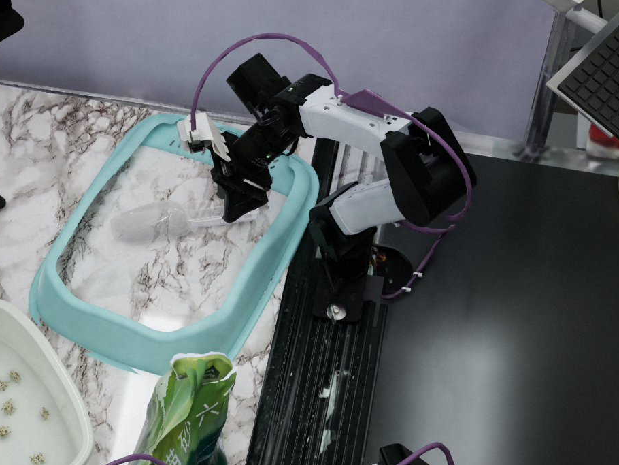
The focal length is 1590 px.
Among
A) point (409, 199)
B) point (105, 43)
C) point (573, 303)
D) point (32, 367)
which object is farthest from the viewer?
point (105, 43)

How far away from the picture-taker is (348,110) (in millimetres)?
2095

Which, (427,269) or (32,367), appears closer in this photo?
(32,367)

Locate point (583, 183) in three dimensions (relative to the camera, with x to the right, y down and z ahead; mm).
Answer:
(430, -77, 2501)

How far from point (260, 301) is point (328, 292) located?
0.101 metres

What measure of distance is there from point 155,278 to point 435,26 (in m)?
0.564

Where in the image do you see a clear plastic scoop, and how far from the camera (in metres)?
[151,227], 2.363 metres

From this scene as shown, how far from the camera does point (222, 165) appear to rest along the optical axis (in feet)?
7.417

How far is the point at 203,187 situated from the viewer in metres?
2.456

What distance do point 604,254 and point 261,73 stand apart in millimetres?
608

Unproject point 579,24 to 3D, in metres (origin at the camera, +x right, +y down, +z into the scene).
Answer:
(0.390, -0.300, 2.295)

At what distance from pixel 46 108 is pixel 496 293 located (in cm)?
77.3

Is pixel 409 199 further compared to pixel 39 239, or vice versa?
pixel 39 239

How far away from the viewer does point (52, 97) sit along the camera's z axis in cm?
254.8

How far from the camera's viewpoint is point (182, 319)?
2309 millimetres

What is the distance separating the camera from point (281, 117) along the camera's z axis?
7.085ft

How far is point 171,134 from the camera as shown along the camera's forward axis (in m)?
2.506

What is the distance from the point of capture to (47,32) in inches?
99.17
